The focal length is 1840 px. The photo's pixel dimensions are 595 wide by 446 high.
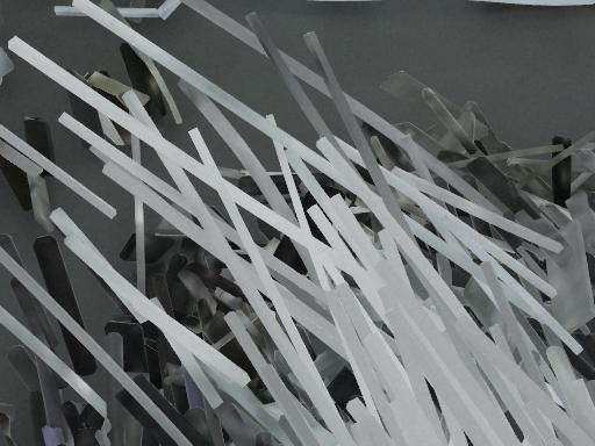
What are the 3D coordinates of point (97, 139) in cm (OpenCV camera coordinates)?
(-5.0, -2.1, 45.8)

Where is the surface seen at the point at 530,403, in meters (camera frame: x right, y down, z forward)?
(0.051, 0.040, 0.405)

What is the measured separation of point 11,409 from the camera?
585 mm

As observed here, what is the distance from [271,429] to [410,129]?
148mm

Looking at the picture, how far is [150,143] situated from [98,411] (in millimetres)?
109

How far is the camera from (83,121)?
68.3 centimetres

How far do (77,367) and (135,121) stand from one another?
0.118 m

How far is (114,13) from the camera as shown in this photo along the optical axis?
25.74 inches

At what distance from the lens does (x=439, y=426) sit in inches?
15.11

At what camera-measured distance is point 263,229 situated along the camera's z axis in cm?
62.8

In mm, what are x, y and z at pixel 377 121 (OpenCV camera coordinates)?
(23, -29, 531)

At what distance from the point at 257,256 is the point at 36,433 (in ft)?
0.562

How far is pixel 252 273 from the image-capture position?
47.8 centimetres

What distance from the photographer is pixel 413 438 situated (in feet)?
1.306

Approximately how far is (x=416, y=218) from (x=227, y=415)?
0.120 meters

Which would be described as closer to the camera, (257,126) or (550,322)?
(257,126)

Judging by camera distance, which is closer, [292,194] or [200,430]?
[292,194]

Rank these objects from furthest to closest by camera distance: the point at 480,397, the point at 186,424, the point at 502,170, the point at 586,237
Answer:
the point at 502,170
the point at 586,237
the point at 186,424
the point at 480,397

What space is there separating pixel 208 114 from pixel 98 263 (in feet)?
0.244

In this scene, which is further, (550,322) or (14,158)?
(14,158)

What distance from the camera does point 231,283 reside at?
1.842 ft

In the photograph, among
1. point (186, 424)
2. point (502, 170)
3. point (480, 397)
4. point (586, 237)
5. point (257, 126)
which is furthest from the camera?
point (502, 170)

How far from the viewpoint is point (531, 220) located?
1.921 ft
